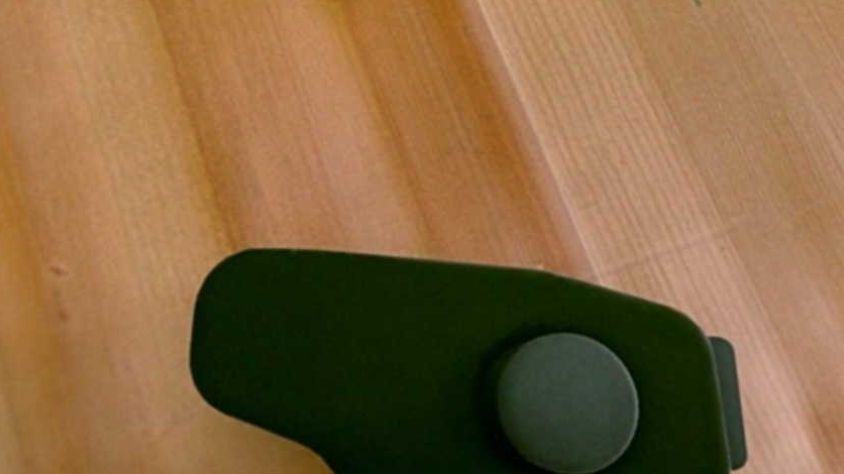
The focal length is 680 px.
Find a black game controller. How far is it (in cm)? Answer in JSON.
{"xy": [588, 454], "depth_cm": 10.3}
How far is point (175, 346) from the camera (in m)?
0.20
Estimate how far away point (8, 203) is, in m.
0.21
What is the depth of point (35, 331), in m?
0.20
